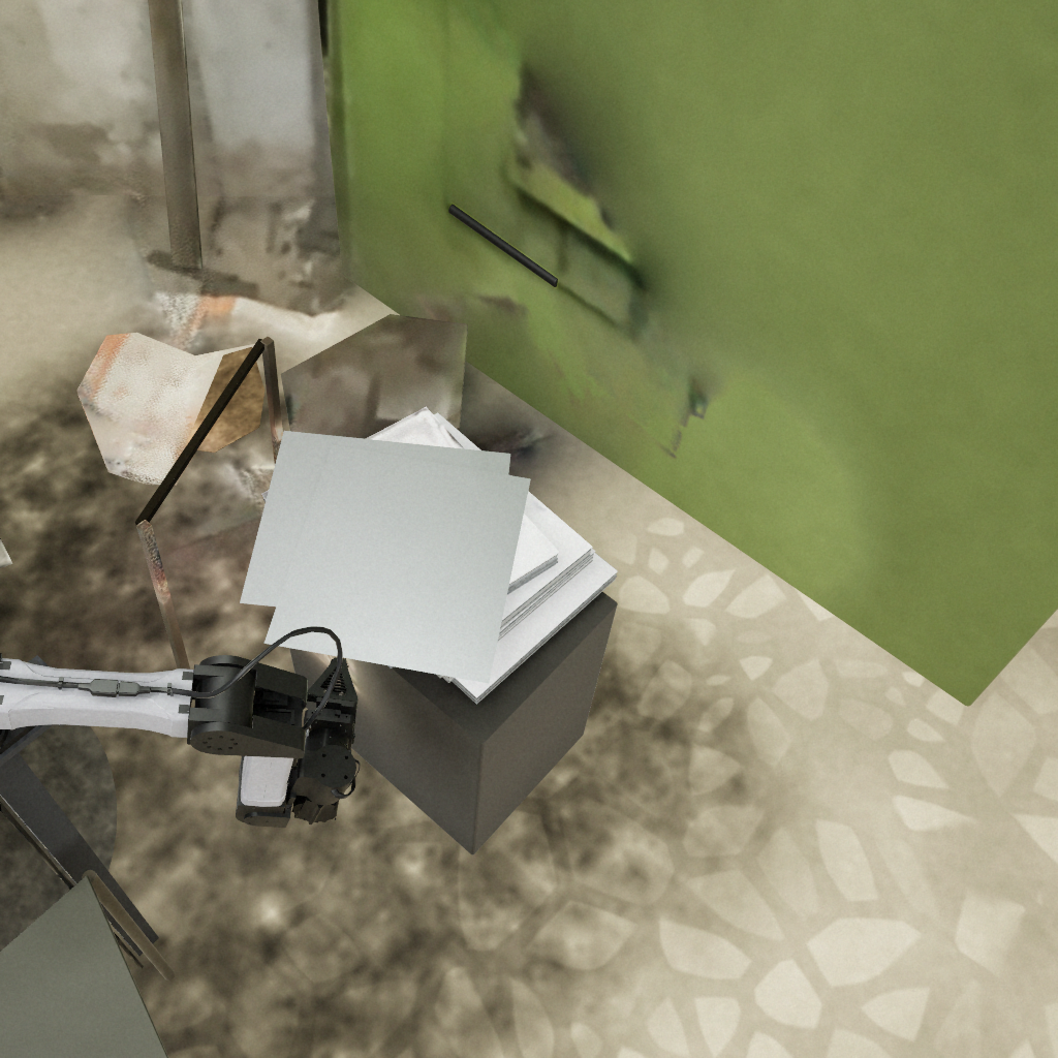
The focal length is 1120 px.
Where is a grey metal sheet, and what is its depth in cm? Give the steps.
Location: (417, 547)
Endpoints: (298, 543), (510, 581)
Size in the image = sqrt((510 - 298)^2 + (581 - 543)^2) = 215 px
Physical size: about 32.4 cm
Distance from the camera = focal length * physical size / size in the image = 1120 * 32.4 / 215 = 168.8 cm
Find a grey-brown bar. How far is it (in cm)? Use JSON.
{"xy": [162, 21], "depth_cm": 257.7}
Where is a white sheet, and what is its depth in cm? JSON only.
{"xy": [423, 424], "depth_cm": 184.1}
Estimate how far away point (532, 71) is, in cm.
203.5
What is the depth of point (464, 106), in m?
2.21
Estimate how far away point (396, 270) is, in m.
2.73
